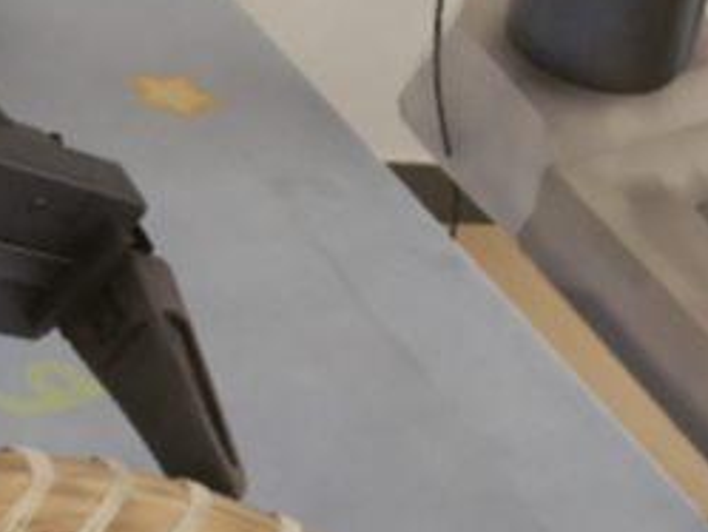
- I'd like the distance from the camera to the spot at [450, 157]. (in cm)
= 76.2
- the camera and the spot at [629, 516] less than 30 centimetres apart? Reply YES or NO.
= NO
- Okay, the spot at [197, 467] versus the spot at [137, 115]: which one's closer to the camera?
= spot at [197, 467]
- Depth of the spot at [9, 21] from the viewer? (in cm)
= 73.5
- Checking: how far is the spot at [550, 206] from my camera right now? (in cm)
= 72.1
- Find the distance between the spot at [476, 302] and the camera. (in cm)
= 67.5
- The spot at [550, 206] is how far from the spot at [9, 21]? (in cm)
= 24.0
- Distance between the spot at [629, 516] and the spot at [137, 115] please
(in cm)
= 26.1
